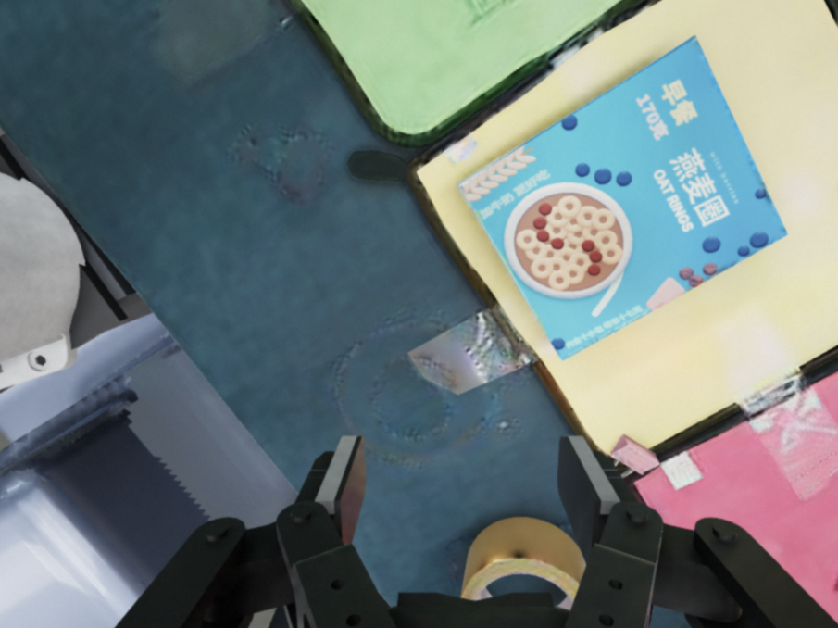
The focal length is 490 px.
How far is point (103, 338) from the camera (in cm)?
75.7
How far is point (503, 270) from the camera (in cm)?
36.1
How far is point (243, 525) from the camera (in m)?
0.116
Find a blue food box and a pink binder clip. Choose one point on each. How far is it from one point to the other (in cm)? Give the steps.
Blue food box: pixel (635, 181), depth ≈ 30.6 cm
Pink binder clip: pixel (643, 458), depth ≈ 37.8 cm
Offset in the image plane ≈ 20.0 cm
Depth offset = 37.8 − 30.6 = 7.2 cm
Straight-line distance = √(offset in the image plane² + depth offset²) = √(20.0² + 7.2²) = 21.3 cm
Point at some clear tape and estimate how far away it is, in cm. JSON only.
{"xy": [243, 2], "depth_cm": 33.0}
